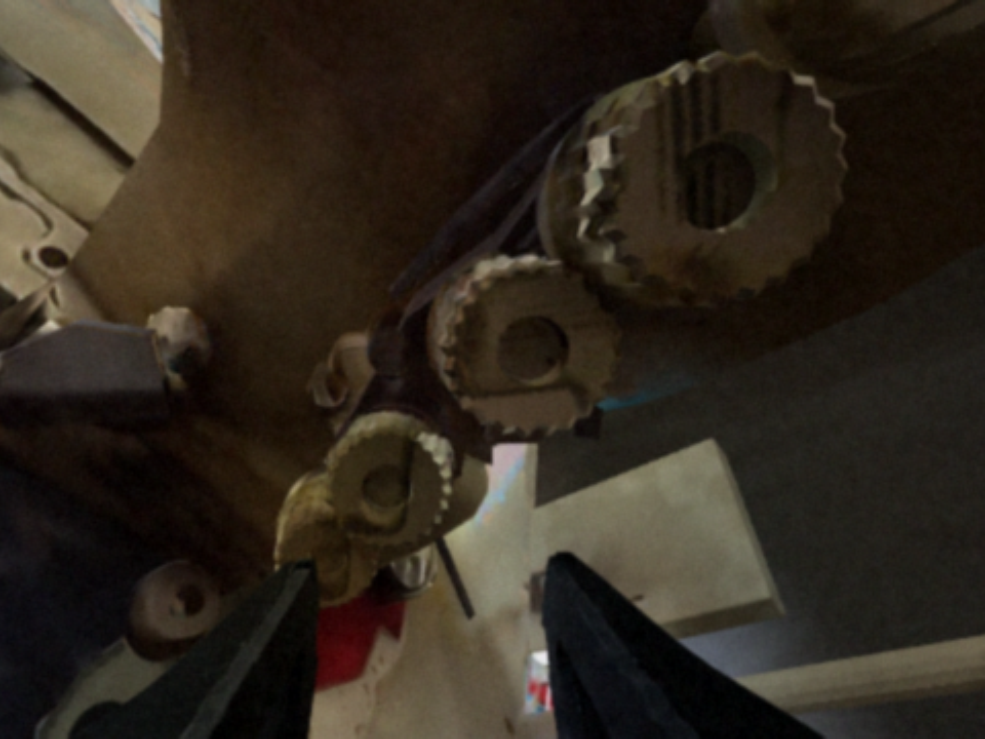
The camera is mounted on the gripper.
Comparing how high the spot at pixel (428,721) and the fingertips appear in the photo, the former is lower.
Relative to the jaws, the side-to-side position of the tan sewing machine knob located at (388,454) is 0.8cm to the left.
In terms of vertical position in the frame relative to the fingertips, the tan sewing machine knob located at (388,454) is further up.
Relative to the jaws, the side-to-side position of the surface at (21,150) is 13.8cm to the left.
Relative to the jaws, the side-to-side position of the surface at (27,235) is 12.7cm to the left.
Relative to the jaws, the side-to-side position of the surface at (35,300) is 12.8cm to the left.
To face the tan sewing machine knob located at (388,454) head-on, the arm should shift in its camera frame up.
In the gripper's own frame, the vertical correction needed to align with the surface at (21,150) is 6.6cm up.
